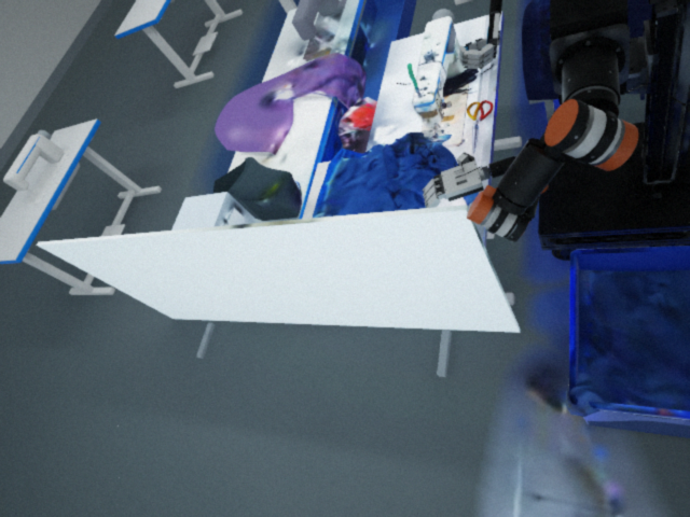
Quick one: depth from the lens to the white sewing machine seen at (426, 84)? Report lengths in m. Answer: about 1.78 meters
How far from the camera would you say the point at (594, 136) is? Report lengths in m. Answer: about 1.12 meters
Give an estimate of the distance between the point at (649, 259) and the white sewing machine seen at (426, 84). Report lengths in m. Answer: about 1.01 meters
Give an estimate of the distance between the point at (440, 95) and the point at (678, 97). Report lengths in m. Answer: about 0.76 meters
